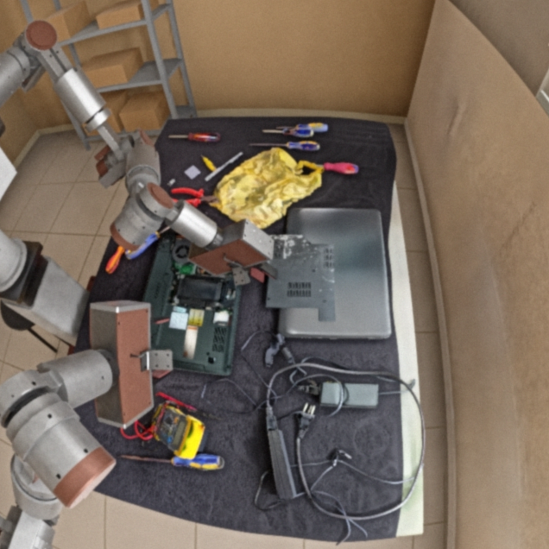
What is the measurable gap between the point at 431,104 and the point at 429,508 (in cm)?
204.9

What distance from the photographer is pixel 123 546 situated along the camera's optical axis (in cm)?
105.1

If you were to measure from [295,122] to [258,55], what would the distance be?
120.6 cm

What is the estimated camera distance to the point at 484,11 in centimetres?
78.2

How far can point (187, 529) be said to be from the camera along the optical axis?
1.098 meters

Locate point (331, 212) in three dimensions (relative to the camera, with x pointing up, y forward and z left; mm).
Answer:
(156, 813, -142)

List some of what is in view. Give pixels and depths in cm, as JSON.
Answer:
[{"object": "multimeter", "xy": [189, 438], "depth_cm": 51.6}, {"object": "crumpled yellow bag", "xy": [252, 186], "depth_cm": 88.8}, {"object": "short power adapter", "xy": [362, 393], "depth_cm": 59.9}, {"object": "silver laptop", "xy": [360, 305], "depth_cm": 68.8}]

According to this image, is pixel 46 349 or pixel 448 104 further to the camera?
pixel 46 349

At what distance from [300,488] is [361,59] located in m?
2.189

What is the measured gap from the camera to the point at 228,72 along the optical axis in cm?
195.1

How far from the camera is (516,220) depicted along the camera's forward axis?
0.793m

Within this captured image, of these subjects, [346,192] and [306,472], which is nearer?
[306,472]

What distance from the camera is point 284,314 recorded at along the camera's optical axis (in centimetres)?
70.1

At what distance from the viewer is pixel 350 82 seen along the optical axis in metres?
1.898

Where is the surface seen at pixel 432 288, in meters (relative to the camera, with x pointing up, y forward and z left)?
(-0.081, 1.507, -0.778)

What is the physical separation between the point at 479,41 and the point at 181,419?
5.107 feet

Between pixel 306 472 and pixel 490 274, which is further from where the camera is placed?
pixel 490 274

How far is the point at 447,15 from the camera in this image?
1129 millimetres
